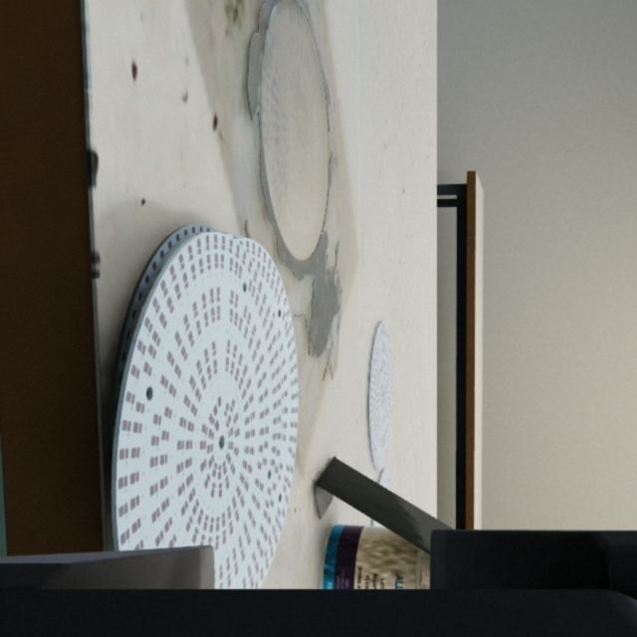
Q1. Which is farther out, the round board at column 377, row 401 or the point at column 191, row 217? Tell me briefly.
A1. I think the round board at column 377, row 401.

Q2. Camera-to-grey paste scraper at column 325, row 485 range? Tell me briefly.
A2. Its depth is about 421 mm.

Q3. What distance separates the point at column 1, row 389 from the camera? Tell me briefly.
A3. It's 208 mm away.

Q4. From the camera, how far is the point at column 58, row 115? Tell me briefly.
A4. It's roughly 196 mm from the lens.

